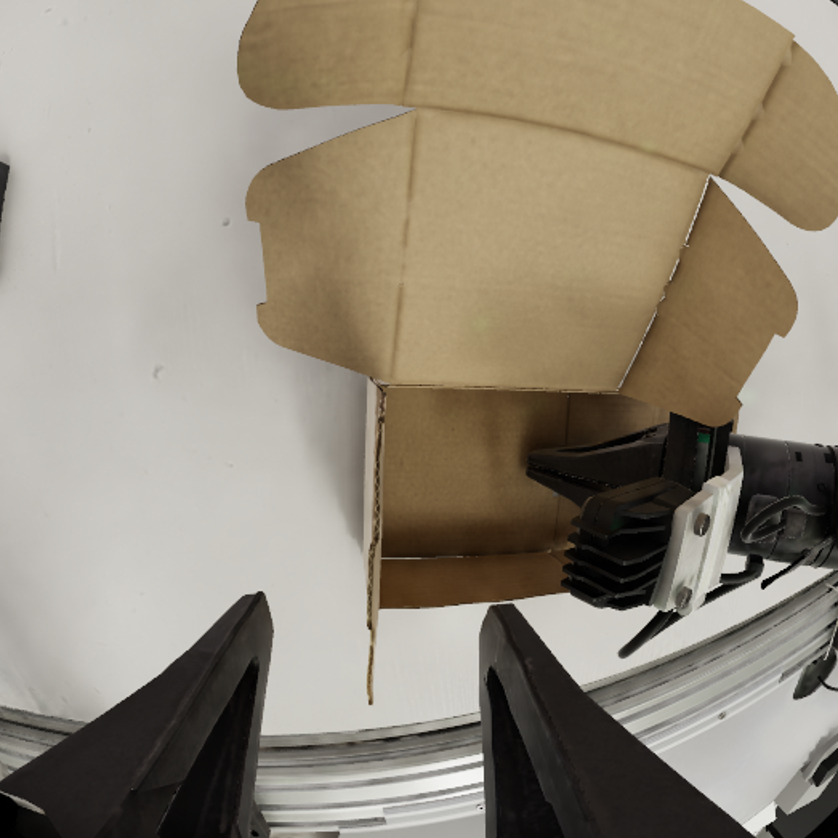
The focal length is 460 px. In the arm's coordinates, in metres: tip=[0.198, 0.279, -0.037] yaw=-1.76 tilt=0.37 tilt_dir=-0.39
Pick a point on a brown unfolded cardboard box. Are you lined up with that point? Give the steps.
Brown unfolded cardboard box: pixel (548, 55)
Going straight down, the gripper lands at: (372, 582)
Gap right in the image ~ 0.039 m
Gap up in the image ~ 0.139 m
Image right, in the arm's axes = (cos(yaw), sin(yaw)) = (cos(-1.76), sin(-1.76)) = (-0.188, -0.982)
Image up, in the arm's axes = (-sin(yaw), cos(yaw)) = (0.982, -0.188)
Move = gap right * image right + gap up * image up = 0.039 * (-0.188, -0.982) + 0.139 * (0.982, -0.188) = (0.129, -0.064) m
New position = tip + move = (0.198, 0.279) + (0.129, -0.064) = (0.327, 0.215) m
Distance to move = sqrt(0.129**2 + (-0.064)**2) = 0.144 m
Lined up (within 0.02 m)? 0.144 >= 0.02, so no
